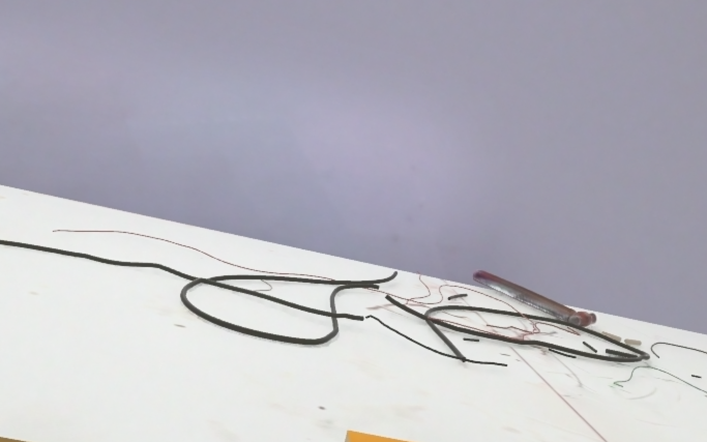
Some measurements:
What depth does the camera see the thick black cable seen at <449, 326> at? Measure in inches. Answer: Approx. 40.6 in.
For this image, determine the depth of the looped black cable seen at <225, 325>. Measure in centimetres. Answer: Approx. 79.2 cm.
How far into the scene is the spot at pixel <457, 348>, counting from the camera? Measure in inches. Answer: Approx. 36.4 in.
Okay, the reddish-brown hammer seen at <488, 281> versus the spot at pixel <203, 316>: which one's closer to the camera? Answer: The spot at pixel <203, 316>.
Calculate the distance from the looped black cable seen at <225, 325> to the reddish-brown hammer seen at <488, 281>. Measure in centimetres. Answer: Approx. 80.4 cm.
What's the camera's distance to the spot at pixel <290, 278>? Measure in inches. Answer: Approx. 42.9 in.
